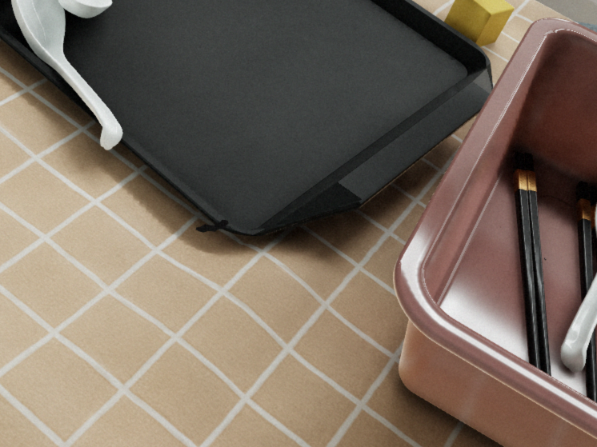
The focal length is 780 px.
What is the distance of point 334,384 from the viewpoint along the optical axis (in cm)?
41.1

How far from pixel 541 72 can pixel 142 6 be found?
0.284 m

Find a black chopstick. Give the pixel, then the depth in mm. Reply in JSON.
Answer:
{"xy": [582, 222], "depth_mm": 529}

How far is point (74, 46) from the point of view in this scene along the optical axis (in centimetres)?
52.3

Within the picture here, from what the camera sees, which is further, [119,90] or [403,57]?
[403,57]

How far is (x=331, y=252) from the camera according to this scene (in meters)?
0.468

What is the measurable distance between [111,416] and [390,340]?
16.0 centimetres

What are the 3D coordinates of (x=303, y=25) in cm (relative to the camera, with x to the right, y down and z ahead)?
(0.4, -15.2, 60.3)

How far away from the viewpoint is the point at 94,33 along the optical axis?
1.758ft

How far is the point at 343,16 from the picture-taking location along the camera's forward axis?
0.626 meters

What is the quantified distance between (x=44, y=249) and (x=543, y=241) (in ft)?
1.025

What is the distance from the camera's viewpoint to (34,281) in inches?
15.91

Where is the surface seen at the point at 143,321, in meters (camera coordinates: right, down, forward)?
(-0.080, 0.050, 0.402)

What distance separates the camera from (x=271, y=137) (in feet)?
1.683

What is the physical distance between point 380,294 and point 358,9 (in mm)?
279

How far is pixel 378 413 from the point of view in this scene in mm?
406

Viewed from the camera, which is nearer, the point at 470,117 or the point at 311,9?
the point at 470,117

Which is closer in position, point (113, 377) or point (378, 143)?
point (113, 377)
